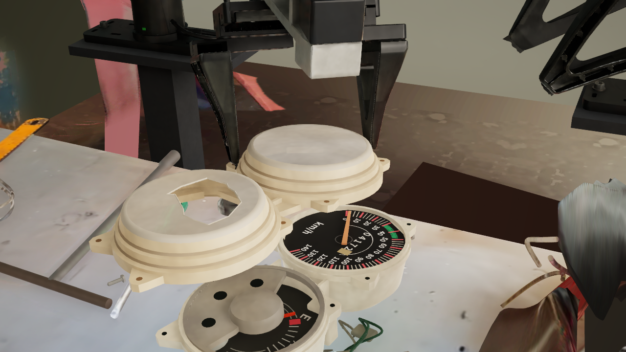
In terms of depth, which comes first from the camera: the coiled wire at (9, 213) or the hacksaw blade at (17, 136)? The coiled wire is closer.
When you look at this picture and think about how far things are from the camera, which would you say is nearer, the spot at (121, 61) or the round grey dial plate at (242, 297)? Closer: the round grey dial plate at (242, 297)
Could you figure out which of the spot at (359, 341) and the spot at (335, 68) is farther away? The spot at (359, 341) lies farther out.
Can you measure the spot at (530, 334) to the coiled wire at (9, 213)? About 46.7 centimetres apart.
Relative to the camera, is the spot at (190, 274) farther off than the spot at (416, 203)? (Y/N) N
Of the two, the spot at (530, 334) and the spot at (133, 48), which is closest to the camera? Pretty sure it's the spot at (530, 334).
